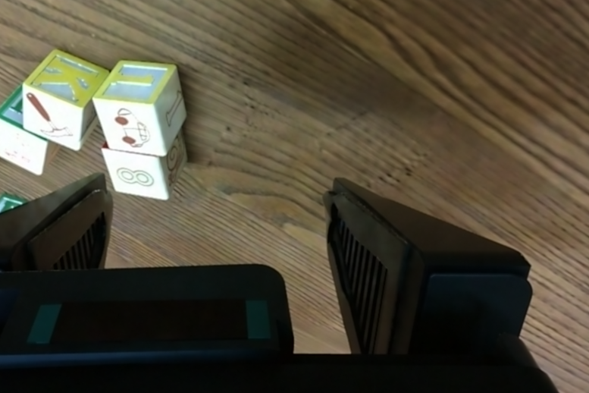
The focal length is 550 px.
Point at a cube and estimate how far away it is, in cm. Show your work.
Pixel: (130, 171)
Opposite edges: (109, 173), (186, 161)
Apparent size = √((186 − 109)² + (173 − 161)²) = 78 px
True size ≈ 4.0 cm
Depth = focal length × true size ÷ apparent size = 550 × 4.0 ÷ 78 = 28.2 cm
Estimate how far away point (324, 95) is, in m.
0.24
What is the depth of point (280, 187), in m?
0.29
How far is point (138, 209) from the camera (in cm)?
33.9
